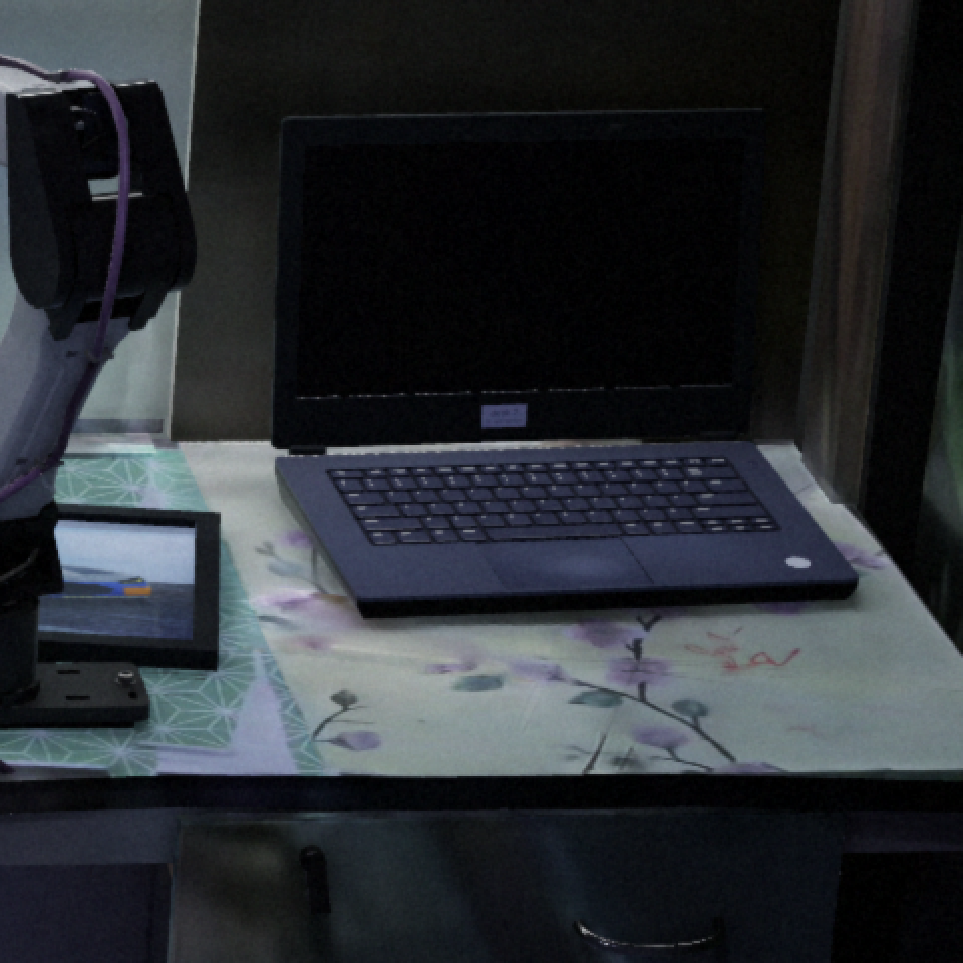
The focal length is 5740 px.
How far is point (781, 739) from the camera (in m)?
3.59
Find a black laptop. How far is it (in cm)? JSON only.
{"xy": [416, 322], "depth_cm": 391.6}
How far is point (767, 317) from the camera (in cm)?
404.3
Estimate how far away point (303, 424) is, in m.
3.91
